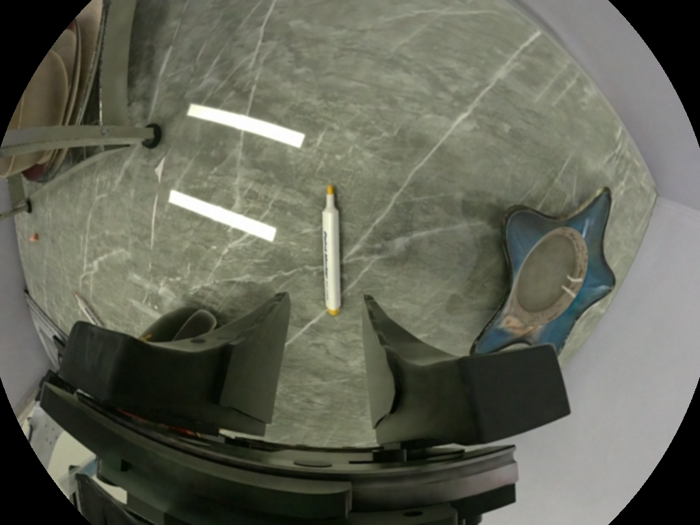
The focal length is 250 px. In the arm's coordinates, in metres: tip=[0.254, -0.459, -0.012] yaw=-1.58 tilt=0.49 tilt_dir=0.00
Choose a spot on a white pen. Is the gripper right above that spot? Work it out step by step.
White pen: pixel (332, 226)
Going straight down, the gripper lands at: (332, 246)
Offset right in the image ≈ 0.000 m
Offset up in the image ≈ 0.016 m
Image right, in the arm's axes = (cos(yaw), sin(yaw)) = (cos(-1.58), sin(-1.58)) = (-0.009, -1.000)
Image up, in the arm's axes = (-sin(yaw), cos(yaw)) = (1.000, -0.009)
Move = offset right · image right + offset up · image up = 0.000 · (-0.009, -1.000) + 0.016 · (1.000, -0.009) = (0.016, 0.000) m
Target = tip + move = (0.254, -0.459) + (0.016, 0.000) = (0.270, -0.459) m
Distance to move = √(0.016² + 0.000²) = 0.016 m
Lined up (within 0.02 m)? 0.016 < 0.02, so yes
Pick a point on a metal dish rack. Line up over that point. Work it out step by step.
Metal dish rack: pixel (117, 132)
Going straight down, the gripper lands at: (332, 246)
Offset right in the image ≈ -0.164 m
Offset up in the image ≈ 0.107 m
Image right, in the arm's axes = (cos(yaw), sin(yaw)) = (cos(-1.58), sin(-1.58)) = (-0.009, -1.000)
Image up, in the arm's axes = (-sin(yaw), cos(yaw)) = (1.000, -0.009)
Move = offset right · image right + offset up · image up = -0.164 · (-0.009, -1.000) + 0.107 · (1.000, -0.009) = (0.108, 0.163) m
Target = tip + move = (0.254, -0.459) + (0.108, 0.163) = (0.362, -0.296) m
Distance to move = √(0.108² + 0.163²) = 0.196 m
Already lined up (within 0.02 m)? 0.196 ≥ 0.02, so no
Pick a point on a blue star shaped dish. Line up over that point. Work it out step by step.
Blue star shaped dish: pixel (569, 285)
Going straight down, the gripper lands at: (332, 246)
Offset right in the image ≈ 0.264 m
Offset up in the image ≈ -0.037 m
Image right, in the arm's axes = (cos(yaw), sin(yaw)) = (cos(-1.58), sin(-1.58)) = (-0.009, -1.000)
Image up, in the arm's axes = (-sin(yaw), cos(yaw)) = (1.000, -0.009)
Move = offset right · image right + offset up · image up = 0.264 · (-0.009, -1.000) + (-0.037) · (1.000, -0.009) = (-0.039, -0.264) m
Target = tip + move = (0.254, -0.459) + (-0.039, -0.264) = (0.215, -0.723) m
Distance to move = √((-0.039)² + (-0.264)²) = 0.267 m
Already lined up (within 0.02 m)? 0.267 ≥ 0.02, so no
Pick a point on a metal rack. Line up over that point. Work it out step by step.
Metal rack: pixel (117, 98)
Going straight down, the gripper lands at: (332, 246)
Offset right in the image ≈ -0.196 m
Offset up in the image ≈ 0.149 m
Image right, in the arm's axes = (cos(yaw), sin(yaw)) = (cos(-1.58), sin(-1.58)) = (-0.009, -1.000)
Image up, in the arm's axes = (-sin(yaw), cos(yaw)) = (1.000, -0.009)
Move = offset right · image right + offset up · image up = -0.196 · (-0.009, -1.000) + 0.149 · (1.000, -0.009) = (0.151, 0.195) m
Target = tip + move = (0.254, -0.459) + (0.151, 0.195) = (0.405, -0.264) m
Distance to move = √(0.151² + 0.195²) = 0.247 m
Already lined up (within 0.02 m)? 0.247 ≥ 0.02, so no
